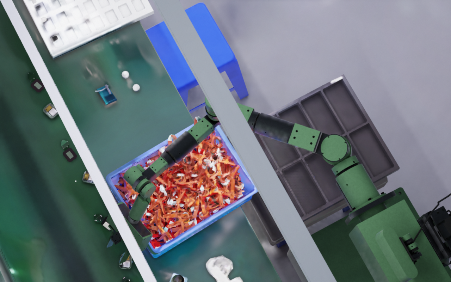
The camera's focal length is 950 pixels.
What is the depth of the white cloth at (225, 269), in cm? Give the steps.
Real size ~ 7.6 cm
Opposite edges: (213, 277), (233, 266)
Apparent size = sqrt((233 - 213)**2 + (277 - 266)**2) = 23 px
Depth = focal length * real size / apparent size = 950 * 7.6 / 23 = 313.9 cm
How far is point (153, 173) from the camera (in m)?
2.91
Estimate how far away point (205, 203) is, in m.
3.15
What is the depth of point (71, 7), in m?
3.40
